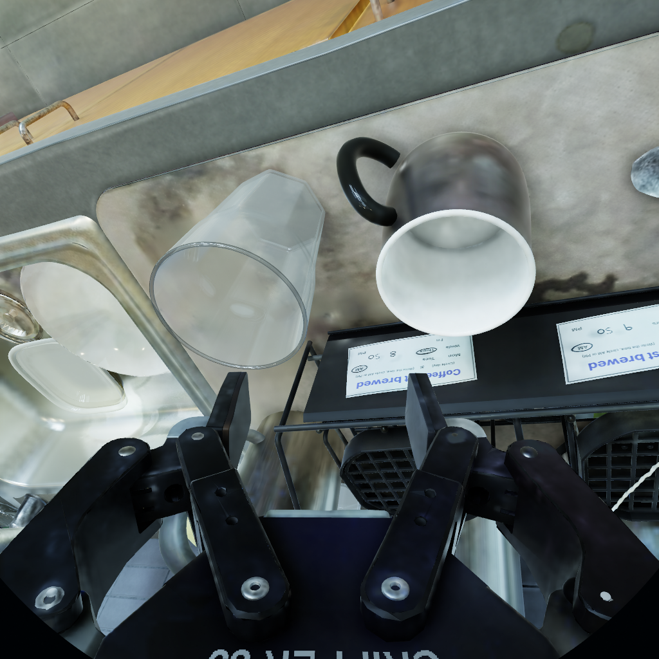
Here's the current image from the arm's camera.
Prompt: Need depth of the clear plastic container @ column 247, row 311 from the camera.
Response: 345 mm

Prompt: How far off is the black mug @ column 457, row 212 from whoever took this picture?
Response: 238 mm

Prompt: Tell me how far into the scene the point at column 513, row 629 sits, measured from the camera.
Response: 92 mm

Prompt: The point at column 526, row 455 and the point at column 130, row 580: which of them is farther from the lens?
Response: the point at column 130, row 580

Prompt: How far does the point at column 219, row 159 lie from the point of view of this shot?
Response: 352 mm

